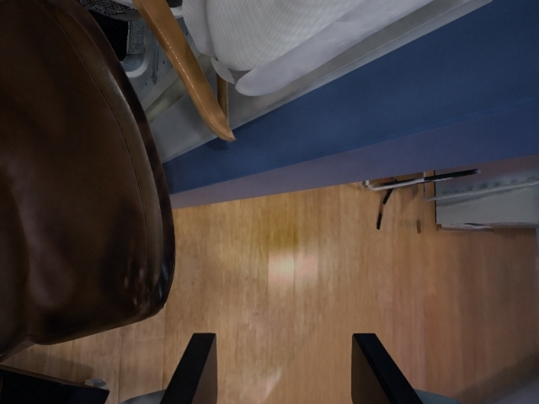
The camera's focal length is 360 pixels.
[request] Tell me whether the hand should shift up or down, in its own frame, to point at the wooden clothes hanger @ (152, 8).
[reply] Shift up.
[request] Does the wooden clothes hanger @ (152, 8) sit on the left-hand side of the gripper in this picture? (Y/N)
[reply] Y
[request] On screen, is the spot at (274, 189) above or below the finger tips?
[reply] In the photo, the spot at (274, 189) is above the finger tips.
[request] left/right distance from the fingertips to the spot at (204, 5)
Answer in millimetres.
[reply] Should be 45mm left.
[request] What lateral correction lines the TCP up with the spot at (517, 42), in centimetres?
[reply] Something like 11.9cm right.
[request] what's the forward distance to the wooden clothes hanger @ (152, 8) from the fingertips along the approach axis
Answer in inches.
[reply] Still 8.6in.
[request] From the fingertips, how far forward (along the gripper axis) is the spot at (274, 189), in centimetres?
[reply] Roughly 39.5cm.
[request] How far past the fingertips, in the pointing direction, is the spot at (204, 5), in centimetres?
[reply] It's 12.7cm.
